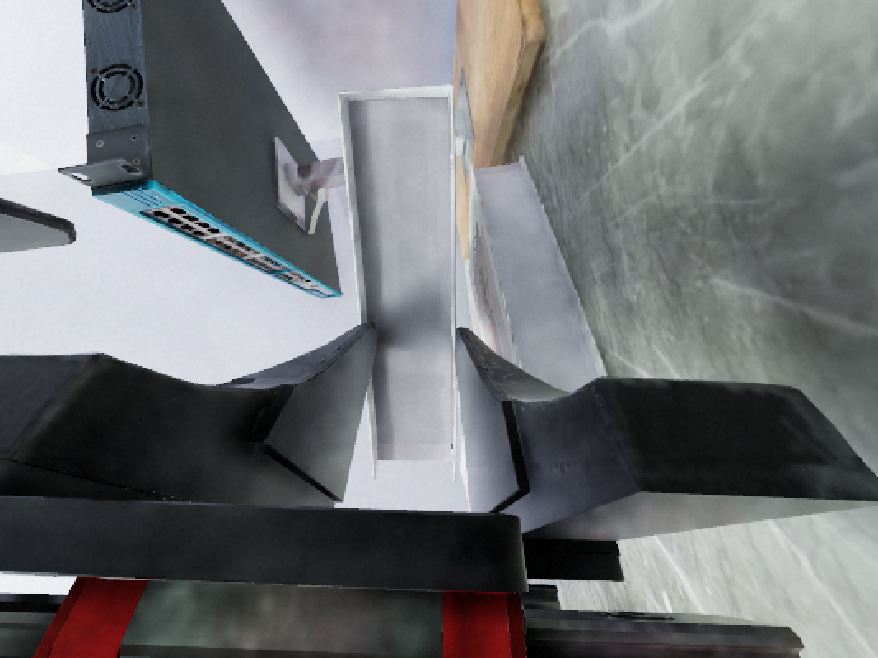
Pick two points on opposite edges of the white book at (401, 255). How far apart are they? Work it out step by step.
Physical size ≈ 16.8 cm
Endpoints: (395, 89), (409, 461)
Apparent size = √((409 − 395)² + (461 − 89)²) = 372 px
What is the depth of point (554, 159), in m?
0.206
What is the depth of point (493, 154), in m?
0.300
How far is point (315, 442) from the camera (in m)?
0.080
